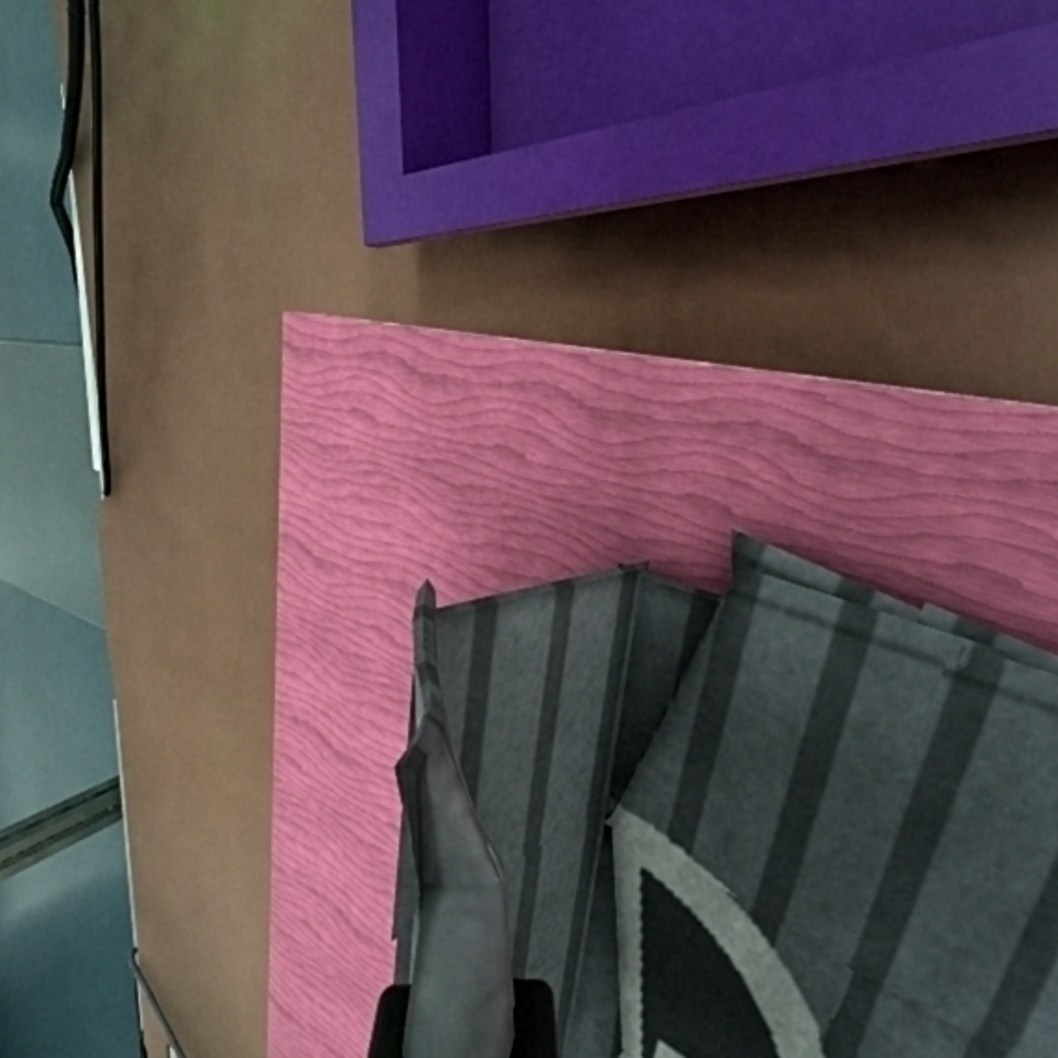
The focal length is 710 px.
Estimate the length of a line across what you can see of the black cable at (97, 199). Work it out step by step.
Actual span ≈ 30.2 cm
Edges: (93, 4), (105, 496)
Span in the image = √((105 − 93)² + (496 − 4)²) = 492 px
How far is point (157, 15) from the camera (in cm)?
41.8
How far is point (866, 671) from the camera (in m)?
0.161
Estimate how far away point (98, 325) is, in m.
0.455
